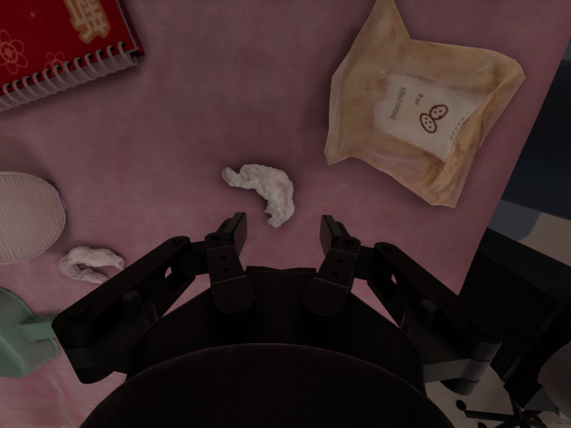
What's the range from the camera to the crumpled white scrap at pixel <280, 183>? Report lengths in centimetres.

18.0 cm

Pixel <130, 39> is how far from the crumpled white scrap at pixel <280, 183>? Report lengths in centimetres.

15.0 cm

From the camera's point of view, which is nearer: the tan snack bag at pixel <442, 107> or pixel <301, 329>?

pixel <301, 329>

Is pixel <130, 39> more than 40 cm from where the picture was taken?

no

